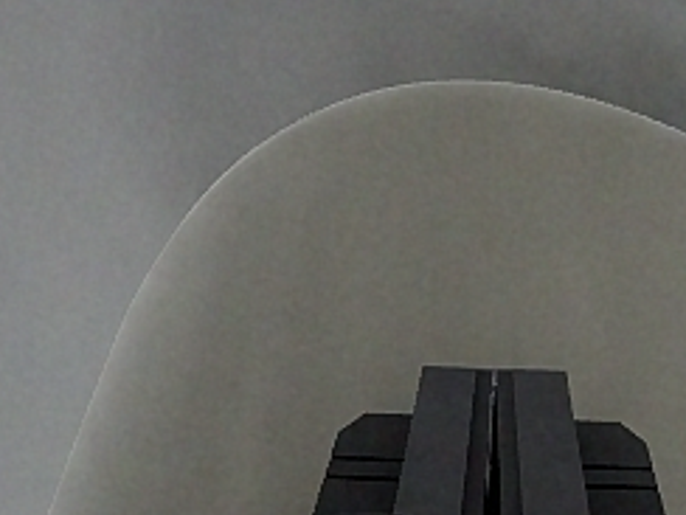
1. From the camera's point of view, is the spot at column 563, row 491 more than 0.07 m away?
Yep
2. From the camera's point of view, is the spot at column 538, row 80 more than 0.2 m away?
Yep
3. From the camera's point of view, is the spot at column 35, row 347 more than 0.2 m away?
Yep
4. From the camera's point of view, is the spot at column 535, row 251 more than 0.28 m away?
Nope
